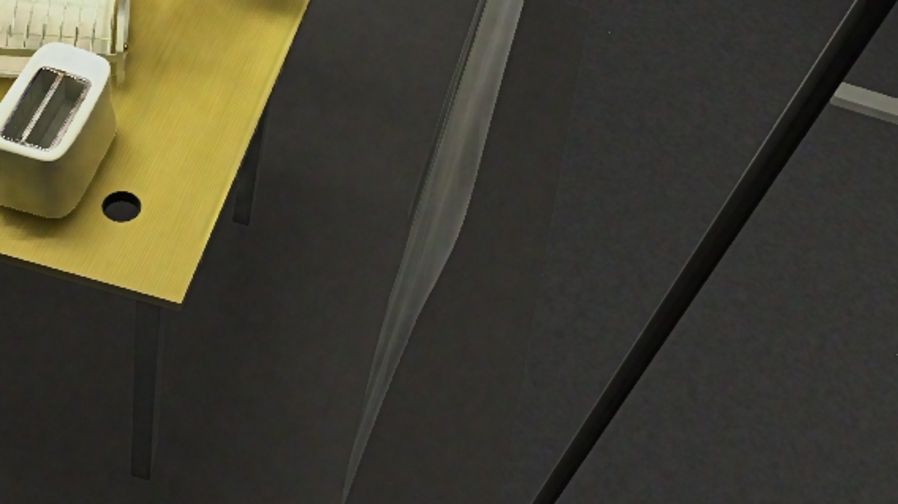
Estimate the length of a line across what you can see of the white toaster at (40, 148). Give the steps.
True size ~ 27.1 cm
Edges: (11, 208), (90, 52)
Apparent size = sqrt((90 - 11)**2 + (208 - 52)**2) = 175 px
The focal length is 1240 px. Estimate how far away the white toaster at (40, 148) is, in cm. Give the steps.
Distance = focal length * true size / apparent size = 1240 * 27.1 / 175 = 192.0 cm
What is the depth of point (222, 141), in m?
2.124
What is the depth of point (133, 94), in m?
2.142
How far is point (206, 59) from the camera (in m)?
2.229
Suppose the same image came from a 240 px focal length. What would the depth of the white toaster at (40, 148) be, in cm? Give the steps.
Distance = focal length * true size / apparent size = 240 * 27.1 / 175 = 37.2 cm
